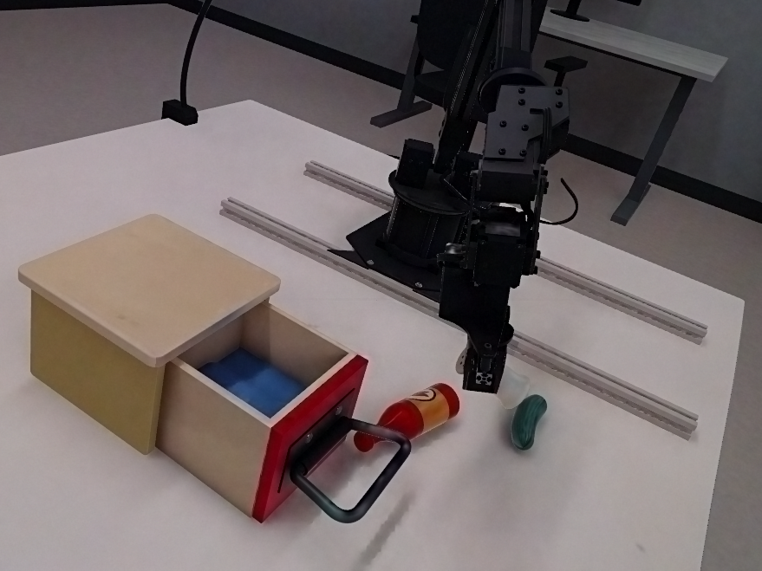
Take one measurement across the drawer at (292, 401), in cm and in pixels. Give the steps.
Physical span ≈ 14.3 cm
Opposite edges: (221, 497), (338, 342)
Span in the image = sqrt((338 - 221)^2 + (497 - 342)^2) = 194 px
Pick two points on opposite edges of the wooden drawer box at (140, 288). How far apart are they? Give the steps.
Physical span ≈ 17.2 cm
Opposite edges: (59, 393), (187, 229)
Span in the image = sqrt((187 - 59)^2 + (393 - 229)^2) = 208 px
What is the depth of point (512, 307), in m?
0.824
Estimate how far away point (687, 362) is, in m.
0.793
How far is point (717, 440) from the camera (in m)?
0.676
